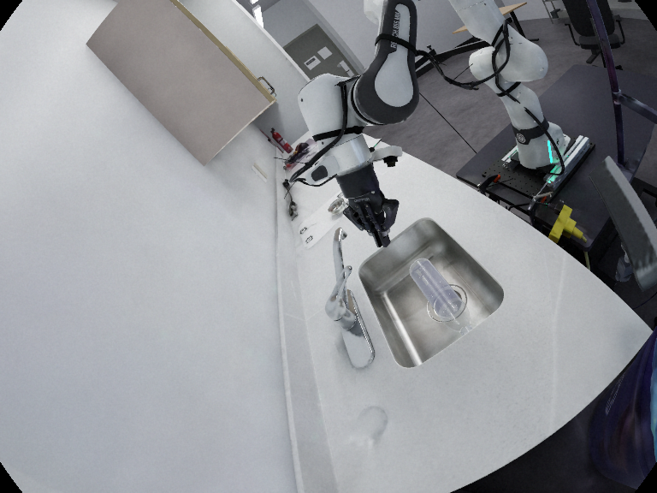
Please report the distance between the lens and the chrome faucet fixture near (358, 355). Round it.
About 0.56 meters.

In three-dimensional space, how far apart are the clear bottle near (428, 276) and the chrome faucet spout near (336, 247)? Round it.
About 0.26 meters.

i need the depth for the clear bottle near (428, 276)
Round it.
About 0.70 meters.

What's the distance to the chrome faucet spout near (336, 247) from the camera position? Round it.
About 0.67 meters.

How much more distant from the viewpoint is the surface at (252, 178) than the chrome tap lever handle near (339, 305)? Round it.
About 0.74 meters.

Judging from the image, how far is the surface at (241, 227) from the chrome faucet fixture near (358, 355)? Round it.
About 0.55 meters.

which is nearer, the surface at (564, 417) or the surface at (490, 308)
The surface at (564, 417).

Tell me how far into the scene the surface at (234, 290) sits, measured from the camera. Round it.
About 0.60 meters.

